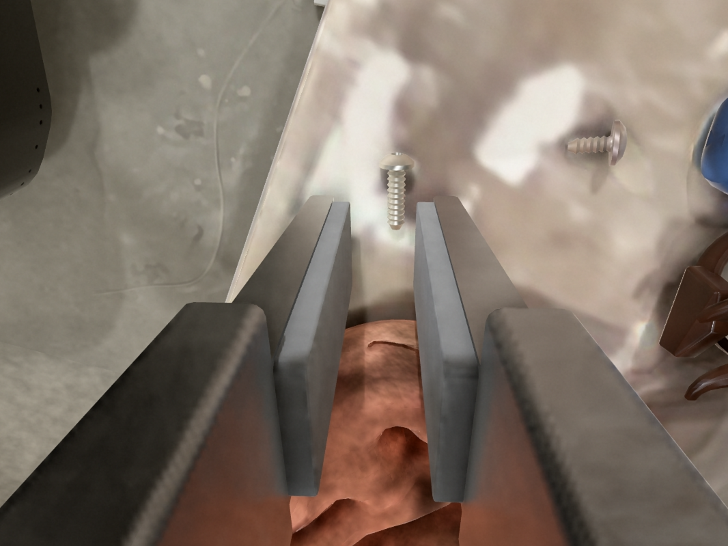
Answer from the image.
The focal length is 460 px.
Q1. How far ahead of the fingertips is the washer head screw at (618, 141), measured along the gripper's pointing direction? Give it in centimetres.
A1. 0.9 cm

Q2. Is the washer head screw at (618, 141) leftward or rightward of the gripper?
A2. right

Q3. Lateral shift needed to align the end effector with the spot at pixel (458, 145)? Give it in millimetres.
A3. right 15 mm

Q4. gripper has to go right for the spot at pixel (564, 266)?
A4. yep

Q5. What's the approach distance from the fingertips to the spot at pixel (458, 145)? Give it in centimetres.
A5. 1.3 cm

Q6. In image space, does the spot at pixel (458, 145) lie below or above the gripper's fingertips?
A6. above

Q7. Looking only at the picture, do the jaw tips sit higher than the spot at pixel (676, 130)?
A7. nope

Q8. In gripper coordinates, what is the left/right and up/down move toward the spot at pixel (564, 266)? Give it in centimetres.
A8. right 4.2 cm / down 1.2 cm

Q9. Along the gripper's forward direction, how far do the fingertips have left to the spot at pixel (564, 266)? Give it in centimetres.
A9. 1.7 cm

